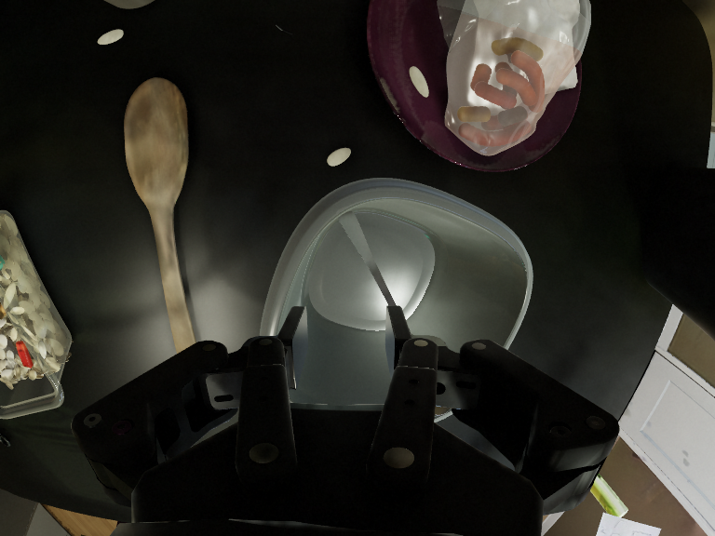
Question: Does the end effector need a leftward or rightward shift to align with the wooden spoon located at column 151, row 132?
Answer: left

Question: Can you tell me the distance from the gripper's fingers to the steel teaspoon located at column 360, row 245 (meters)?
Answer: 0.096 meters

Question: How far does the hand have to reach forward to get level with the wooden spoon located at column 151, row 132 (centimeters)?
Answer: 6.6 centimeters

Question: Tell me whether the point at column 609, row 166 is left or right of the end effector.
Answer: right

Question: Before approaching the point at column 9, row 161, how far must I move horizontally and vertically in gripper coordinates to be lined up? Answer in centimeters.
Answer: 27.8 centimeters to the left, 10.7 centimeters up

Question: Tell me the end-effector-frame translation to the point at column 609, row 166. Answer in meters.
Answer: 0.269 meters to the right, 0.097 meters up, 0.158 meters forward

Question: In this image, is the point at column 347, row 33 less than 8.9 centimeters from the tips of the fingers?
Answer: nope

